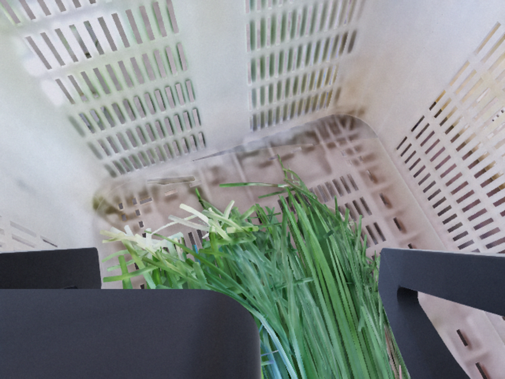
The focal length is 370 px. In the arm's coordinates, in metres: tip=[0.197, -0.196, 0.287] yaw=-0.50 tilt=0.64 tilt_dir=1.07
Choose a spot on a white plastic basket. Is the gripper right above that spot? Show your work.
White plastic basket: pixel (419, 50)
Spot straight below the gripper: (247, 321)
Offset right in the image ≈ 0.185 m
Offset up in the image ≈ 0.271 m
Image right, in the arm's axes = (cos(yaw), sin(yaw)) = (cos(-0.50), sin(-0.50)) = (0.878, -0.479)
Image up, in the arm's axes = (-sin(yaw), cos(yaw)) = (0.479, 0.878)
Move = offset right × image right + offset up × image up = 0.185 × (0.878, -0.479) + 0.271 × (0.479, 0.878) = (0.292, 0.149) m
New position = tip + move = (0.197, -0.196) + (0.292, 0.149) = (0.489, -0.047) m
Distance to move = √(0.292² + 0.149²) = 0.328 m
Lined up (within 0.02 m)? 0.328 ≥ 0.02, so no
